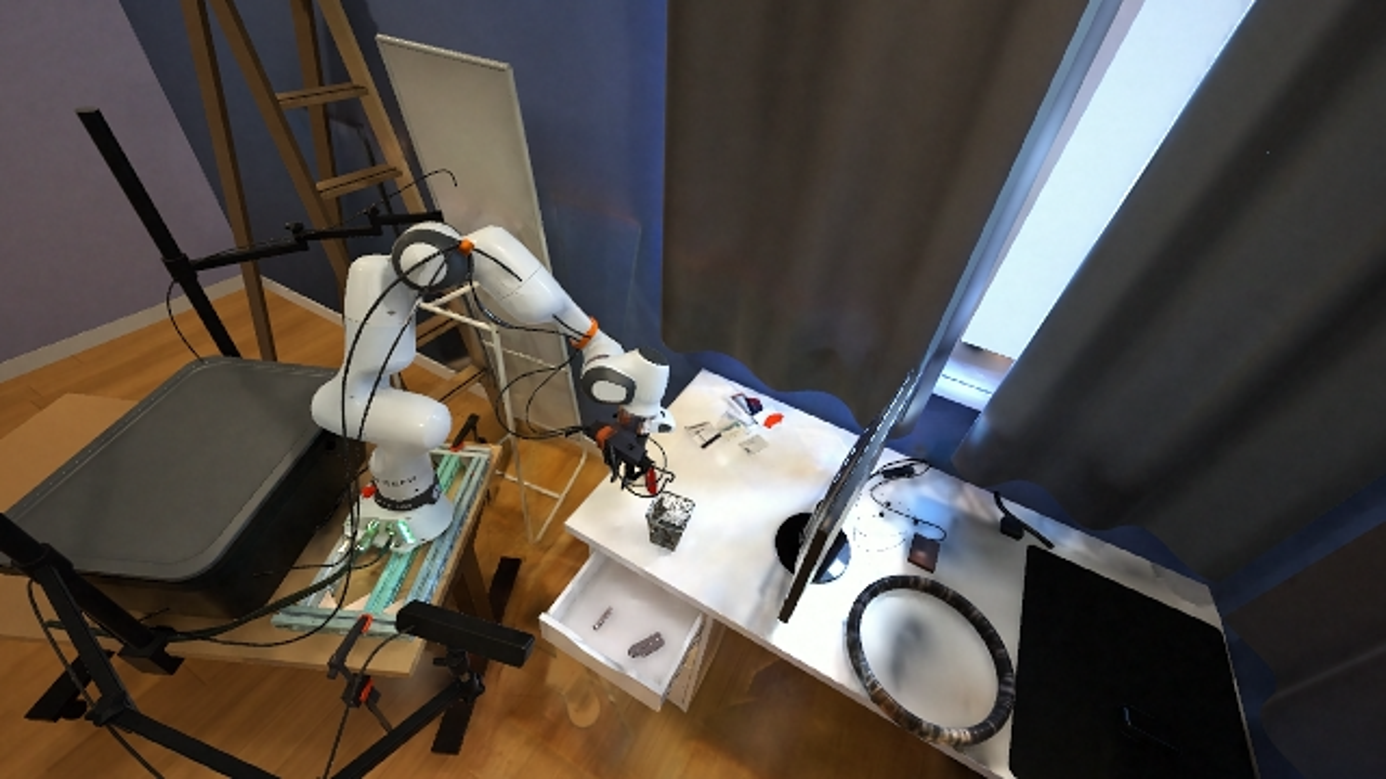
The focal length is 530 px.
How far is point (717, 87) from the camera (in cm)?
121.5
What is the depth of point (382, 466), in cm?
104.6
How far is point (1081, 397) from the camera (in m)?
1.234
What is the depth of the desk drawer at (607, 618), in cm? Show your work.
Real span ≈ 32.5 cm
Edge pixels: (563, 592), (684, 663)
Span in the image = √((684 - 563)² + (663 - 592)²) = 140 px
Depth = focal length · real span / span in the image = 530 · 32.5 / 140 = 123.0 cm
